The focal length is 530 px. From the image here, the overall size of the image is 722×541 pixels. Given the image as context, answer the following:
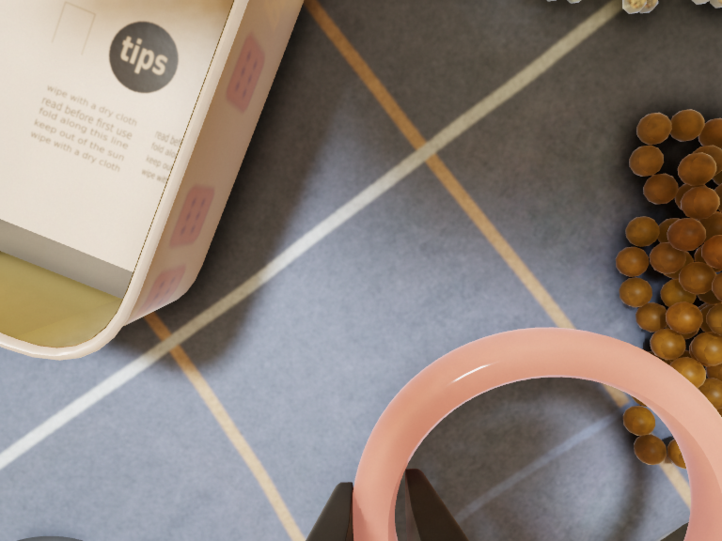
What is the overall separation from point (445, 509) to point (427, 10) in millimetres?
125

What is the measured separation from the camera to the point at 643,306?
14.8 cm

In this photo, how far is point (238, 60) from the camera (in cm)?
11.1

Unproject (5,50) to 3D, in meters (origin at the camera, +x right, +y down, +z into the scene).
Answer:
(-0.095, -0.059, 0.142)

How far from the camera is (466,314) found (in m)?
0.153

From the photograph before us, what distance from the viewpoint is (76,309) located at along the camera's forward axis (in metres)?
0.131

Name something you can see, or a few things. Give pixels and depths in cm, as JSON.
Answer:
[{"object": "pink bangle", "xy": [403, 428], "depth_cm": 9.6}]

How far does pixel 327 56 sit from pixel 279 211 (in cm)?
4.5

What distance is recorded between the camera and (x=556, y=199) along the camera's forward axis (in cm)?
15.0

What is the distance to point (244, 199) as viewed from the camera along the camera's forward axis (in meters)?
0.152

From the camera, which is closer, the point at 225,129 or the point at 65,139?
the point at 225,129

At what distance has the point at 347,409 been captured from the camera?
0.156 metres

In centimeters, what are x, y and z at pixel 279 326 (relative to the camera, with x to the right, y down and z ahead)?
(-2.4, 1.6, 15.5)

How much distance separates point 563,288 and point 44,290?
0.140 metres

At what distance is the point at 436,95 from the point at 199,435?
120mm

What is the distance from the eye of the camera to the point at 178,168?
0.326ft

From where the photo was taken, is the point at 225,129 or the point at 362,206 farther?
the point at 362,206
